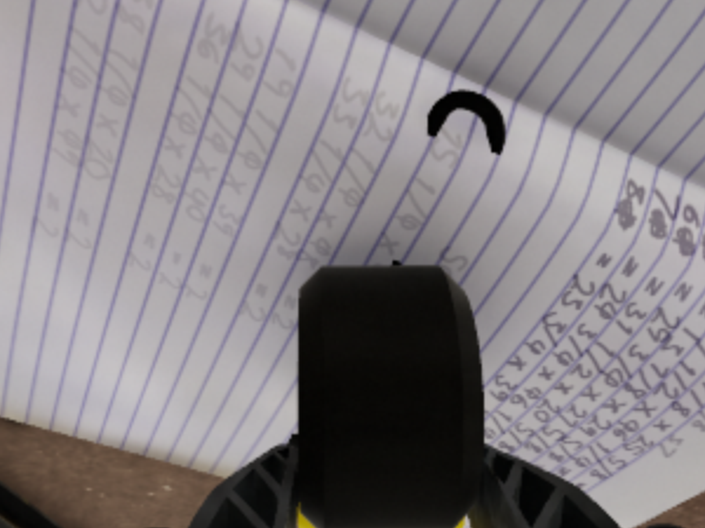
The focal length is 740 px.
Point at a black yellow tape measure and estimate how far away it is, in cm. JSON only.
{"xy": [372, 416], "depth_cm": 13.8}
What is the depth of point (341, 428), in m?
0.138
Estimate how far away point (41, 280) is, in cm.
18.3
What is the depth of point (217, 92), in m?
0.147
